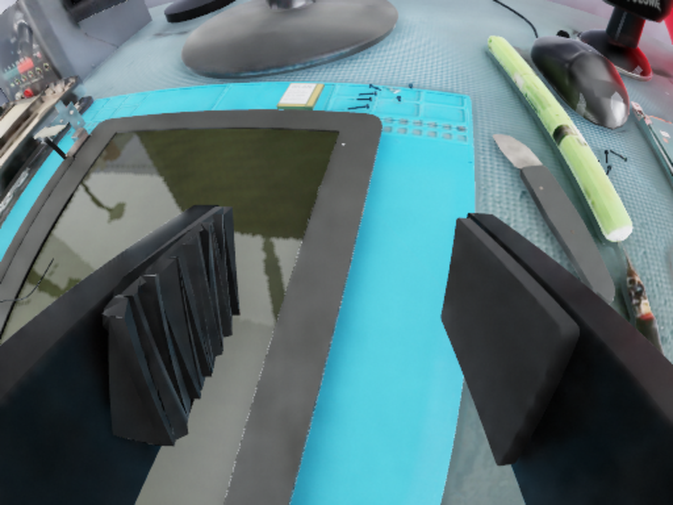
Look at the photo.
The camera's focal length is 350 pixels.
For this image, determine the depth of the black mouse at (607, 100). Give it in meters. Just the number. 0.186
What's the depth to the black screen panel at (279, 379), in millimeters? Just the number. 124
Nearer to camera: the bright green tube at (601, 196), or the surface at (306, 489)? surface at (306, 489)
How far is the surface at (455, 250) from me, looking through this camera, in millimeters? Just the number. 76
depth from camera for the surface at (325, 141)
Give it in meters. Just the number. 0.189
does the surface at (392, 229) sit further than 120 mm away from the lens yes
